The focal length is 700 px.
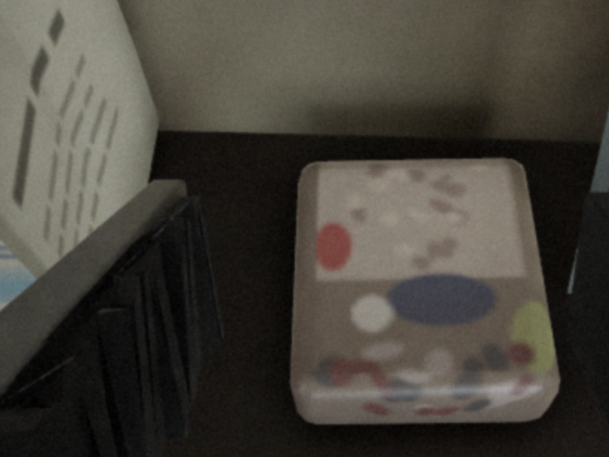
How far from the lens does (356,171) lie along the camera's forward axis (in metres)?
0.165

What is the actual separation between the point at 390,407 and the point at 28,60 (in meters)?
0.094

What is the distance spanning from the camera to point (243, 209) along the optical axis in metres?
0.187

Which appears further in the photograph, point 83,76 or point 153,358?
point 83,76

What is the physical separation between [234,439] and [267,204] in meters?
0.063

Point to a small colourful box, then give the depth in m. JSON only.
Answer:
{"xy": [381, 272], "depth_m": 0.149}

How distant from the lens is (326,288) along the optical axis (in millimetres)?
148

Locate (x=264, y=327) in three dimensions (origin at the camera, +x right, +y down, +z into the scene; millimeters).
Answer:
(-9, 24, 167)

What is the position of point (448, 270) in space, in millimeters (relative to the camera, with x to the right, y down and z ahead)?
(31, 9, 148)

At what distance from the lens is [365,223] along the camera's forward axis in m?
0.156

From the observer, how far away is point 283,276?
0.175m

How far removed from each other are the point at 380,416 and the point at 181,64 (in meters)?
0.102

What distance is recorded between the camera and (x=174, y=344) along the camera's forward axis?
0.070 metres

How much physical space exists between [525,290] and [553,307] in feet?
0.082

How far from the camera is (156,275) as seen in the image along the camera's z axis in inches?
2.61

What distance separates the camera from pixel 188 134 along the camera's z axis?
0.203m
